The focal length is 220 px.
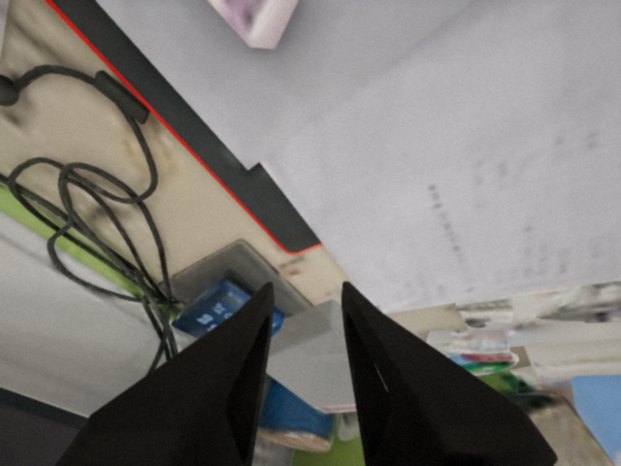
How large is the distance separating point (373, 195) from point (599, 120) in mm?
117

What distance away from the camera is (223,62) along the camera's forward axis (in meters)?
0.128

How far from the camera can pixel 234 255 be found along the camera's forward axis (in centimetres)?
23.8

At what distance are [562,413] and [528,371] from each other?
1.75 inches

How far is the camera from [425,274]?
0.662ft

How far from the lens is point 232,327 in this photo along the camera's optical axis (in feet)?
0.222

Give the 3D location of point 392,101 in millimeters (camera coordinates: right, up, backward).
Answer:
(46, 74, -125)

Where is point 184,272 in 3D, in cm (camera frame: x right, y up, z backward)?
(-15.8, -4.9, -27.8)

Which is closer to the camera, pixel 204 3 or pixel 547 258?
pixel 204 3

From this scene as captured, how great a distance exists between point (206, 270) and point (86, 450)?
24.9cm

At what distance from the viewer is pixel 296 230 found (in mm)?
201

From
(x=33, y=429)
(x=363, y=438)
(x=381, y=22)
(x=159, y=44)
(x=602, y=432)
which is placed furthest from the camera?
(x=602, y=432)

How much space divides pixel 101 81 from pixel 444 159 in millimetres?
229

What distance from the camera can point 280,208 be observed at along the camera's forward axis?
0.620 ft

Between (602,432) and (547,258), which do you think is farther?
(602,432)

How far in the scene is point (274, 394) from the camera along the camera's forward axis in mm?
333

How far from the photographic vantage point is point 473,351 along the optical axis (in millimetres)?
247

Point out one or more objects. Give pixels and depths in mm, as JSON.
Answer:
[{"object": "black desk mat", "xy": [291, 228], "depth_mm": 201}, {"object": "small black rectangular block", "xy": [103, 85], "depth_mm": 148}]
